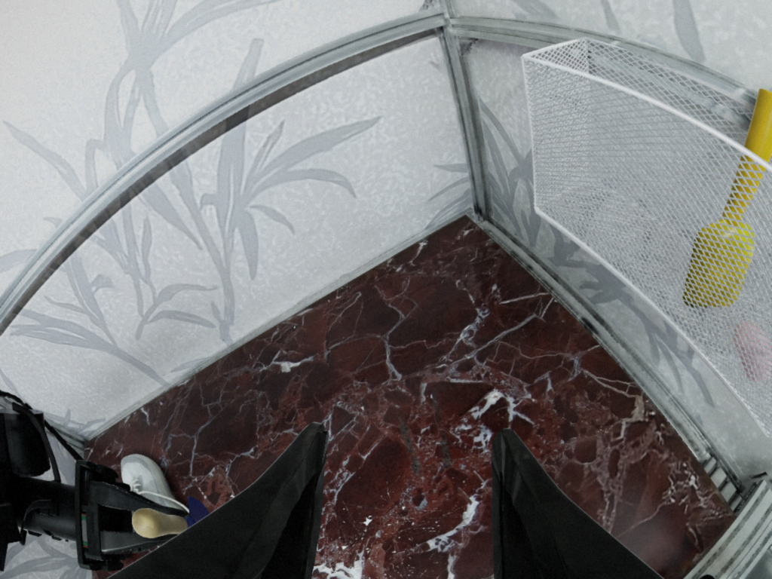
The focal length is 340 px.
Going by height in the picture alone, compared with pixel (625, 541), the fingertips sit higher.
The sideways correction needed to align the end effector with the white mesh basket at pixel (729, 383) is 10 in to the right.
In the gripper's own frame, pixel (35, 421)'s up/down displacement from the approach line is 4 in down.
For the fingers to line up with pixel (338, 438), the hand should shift 4 in to the left.
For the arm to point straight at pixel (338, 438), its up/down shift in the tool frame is 13 in down.
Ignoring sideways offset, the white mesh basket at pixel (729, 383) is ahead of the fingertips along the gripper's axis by 3 in.
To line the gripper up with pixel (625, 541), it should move 11 in to the right and 12 in down.
